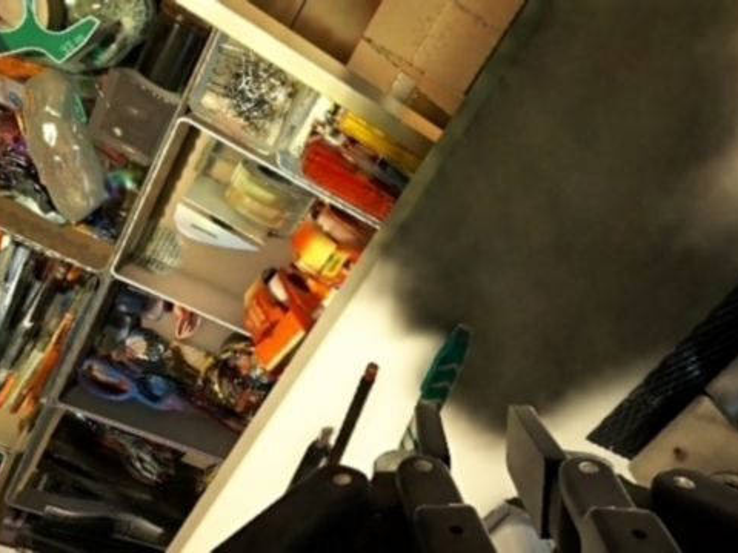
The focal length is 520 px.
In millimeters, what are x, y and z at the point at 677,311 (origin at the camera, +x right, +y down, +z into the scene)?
(190, 21, 318)

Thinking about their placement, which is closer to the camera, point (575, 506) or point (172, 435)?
point (575, 506)

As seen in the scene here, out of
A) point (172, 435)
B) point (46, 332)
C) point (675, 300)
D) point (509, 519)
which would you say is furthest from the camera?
point (172, 435)

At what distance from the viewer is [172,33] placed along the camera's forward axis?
0.365 metres

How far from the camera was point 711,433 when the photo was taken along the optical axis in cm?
29.1

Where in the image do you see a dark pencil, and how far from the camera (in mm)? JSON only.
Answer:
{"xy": [357, 409], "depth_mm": 323}

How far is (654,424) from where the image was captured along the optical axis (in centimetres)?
35.9

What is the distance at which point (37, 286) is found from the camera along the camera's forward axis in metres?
0.460

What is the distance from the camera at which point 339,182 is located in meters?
0.419

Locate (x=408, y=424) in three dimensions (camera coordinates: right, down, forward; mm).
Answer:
(25, 95, 334)

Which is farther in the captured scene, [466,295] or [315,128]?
[315,128]

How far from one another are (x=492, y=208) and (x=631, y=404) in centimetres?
18.1

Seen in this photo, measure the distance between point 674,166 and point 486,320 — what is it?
13.0 centimetres

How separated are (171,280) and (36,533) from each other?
1.042 feet

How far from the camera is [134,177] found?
444mm

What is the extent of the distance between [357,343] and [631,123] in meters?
0.189

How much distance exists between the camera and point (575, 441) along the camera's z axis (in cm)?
36.2

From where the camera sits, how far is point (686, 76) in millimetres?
254
